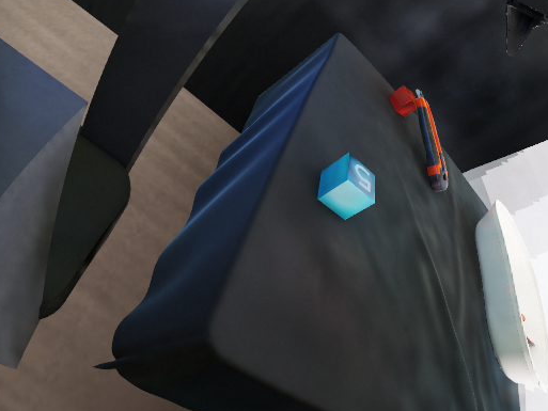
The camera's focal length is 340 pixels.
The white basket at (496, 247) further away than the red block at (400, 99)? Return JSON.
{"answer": false}
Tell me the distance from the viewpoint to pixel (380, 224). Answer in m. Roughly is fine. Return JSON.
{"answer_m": 0.29}
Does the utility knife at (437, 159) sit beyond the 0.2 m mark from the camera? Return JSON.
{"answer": true}
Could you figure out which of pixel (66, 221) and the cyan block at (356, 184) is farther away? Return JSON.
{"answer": "pixel (66, 221)"}
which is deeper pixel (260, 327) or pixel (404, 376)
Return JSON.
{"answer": "pixel (404, 376)"}
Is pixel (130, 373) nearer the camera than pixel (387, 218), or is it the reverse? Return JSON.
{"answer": "pixel (130, 373)"}
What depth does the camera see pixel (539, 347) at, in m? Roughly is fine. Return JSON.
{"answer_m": 0.41}
